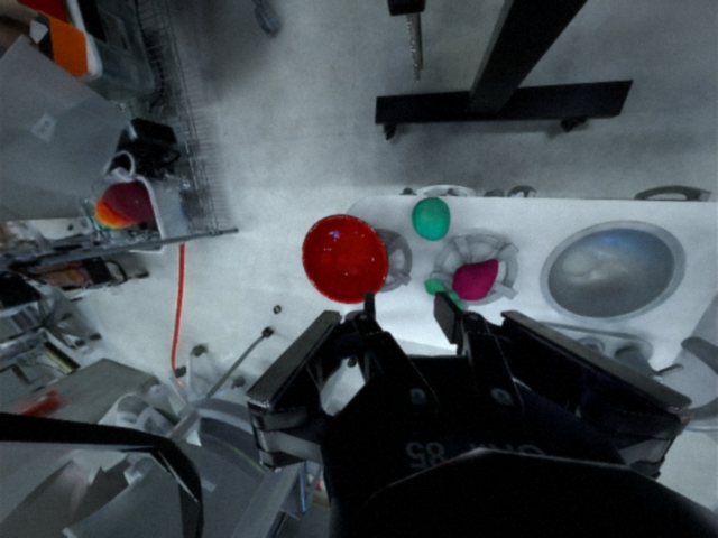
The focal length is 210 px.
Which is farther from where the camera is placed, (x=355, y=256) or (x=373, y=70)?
(x=373, y=70)

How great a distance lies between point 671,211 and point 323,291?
50.8 centimetres

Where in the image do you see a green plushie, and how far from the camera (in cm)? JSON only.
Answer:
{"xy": [438, 215], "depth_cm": 31.7}

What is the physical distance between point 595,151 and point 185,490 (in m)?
0.973

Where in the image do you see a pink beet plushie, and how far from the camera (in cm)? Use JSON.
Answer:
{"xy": [471, 288], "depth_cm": 32.2}

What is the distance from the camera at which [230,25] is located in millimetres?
780

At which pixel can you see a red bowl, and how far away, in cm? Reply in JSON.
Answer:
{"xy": [360, 267], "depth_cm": 41.1}

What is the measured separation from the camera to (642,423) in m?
0.063

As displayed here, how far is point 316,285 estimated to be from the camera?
0.395 meters

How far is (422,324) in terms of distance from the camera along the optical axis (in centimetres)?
44.0

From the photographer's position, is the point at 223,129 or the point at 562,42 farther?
the point at 223,129

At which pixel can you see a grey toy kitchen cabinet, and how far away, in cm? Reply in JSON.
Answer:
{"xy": [682, 189], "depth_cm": 37.6}

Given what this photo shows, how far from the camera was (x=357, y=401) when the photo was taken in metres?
0.071

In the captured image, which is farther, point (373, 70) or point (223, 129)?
point (223, 129)

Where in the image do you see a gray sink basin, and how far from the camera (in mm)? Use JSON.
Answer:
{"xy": [644, 278], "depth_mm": 332}

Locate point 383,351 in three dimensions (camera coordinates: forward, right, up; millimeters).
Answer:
(86, 10, -33)

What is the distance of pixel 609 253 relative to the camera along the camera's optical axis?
35.7 cm

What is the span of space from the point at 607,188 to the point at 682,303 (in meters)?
0.478

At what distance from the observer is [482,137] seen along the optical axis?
65.7 centimetres

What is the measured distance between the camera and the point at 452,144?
0.686 metres

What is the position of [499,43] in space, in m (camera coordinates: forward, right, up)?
(0.316, 0.210, 0.338)

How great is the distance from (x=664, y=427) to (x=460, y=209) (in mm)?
336
